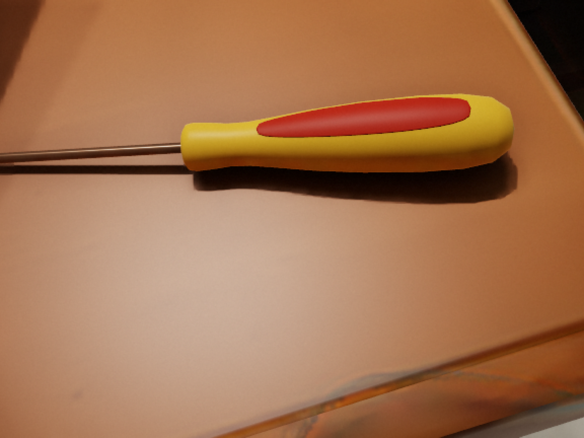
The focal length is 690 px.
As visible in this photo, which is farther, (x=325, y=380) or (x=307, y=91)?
(x=307, y=91)

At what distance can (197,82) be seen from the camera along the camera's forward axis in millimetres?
191

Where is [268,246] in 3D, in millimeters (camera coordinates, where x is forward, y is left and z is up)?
(164, 6, -7)

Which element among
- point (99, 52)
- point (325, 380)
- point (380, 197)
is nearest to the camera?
point (325, 380)

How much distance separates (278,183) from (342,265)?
28 mm

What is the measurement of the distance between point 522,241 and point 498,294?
1.5cm

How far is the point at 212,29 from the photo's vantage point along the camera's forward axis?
0.200m

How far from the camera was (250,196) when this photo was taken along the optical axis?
0.563 ft

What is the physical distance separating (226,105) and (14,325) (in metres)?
0.076

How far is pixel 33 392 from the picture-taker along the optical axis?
15.1cm

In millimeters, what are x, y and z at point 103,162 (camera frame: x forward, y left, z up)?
(179, 49, 15)

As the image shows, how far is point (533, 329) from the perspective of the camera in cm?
15.0

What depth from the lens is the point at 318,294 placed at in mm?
158

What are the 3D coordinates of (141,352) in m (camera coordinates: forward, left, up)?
(0.154, 0.033, -0.030)

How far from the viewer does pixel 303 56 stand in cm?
19.3

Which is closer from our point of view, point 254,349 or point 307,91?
point 254,349

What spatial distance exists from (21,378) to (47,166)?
2.19 inches

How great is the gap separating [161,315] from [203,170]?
0.130 ft

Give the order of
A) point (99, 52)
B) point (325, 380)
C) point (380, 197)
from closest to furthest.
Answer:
point (325, 380)
point (380, 197)
point (99, 52)

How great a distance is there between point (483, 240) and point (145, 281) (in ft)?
0.263

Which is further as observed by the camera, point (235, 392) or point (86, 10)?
point (86, 10)

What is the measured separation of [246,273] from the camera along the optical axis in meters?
0.161

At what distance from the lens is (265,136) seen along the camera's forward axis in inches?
6.45
